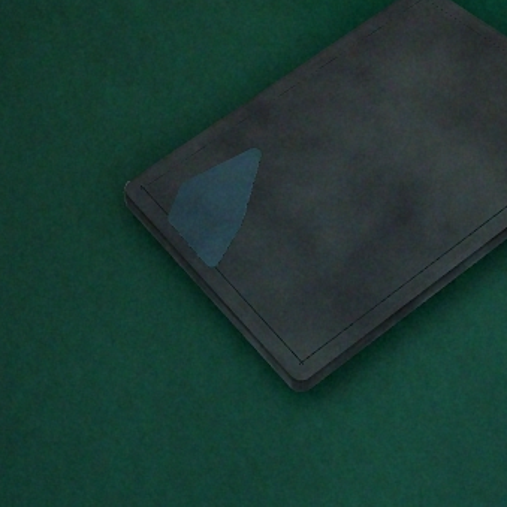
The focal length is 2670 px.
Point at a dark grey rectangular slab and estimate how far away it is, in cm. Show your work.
Position in the image: (352, 198)
Opposite edges: (303, 64), (462, 271)
Size in the image = sqrt((462 - 303)**2 + (271 - 64)**2) = 261 px
Physical size ~ 7.8 cm
Depth = focal length * physical size / size in the image = 2670 * 7.8 / 261 = 79.8 cm
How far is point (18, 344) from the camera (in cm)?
73.8
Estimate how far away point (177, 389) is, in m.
0.736
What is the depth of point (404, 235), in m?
0.749
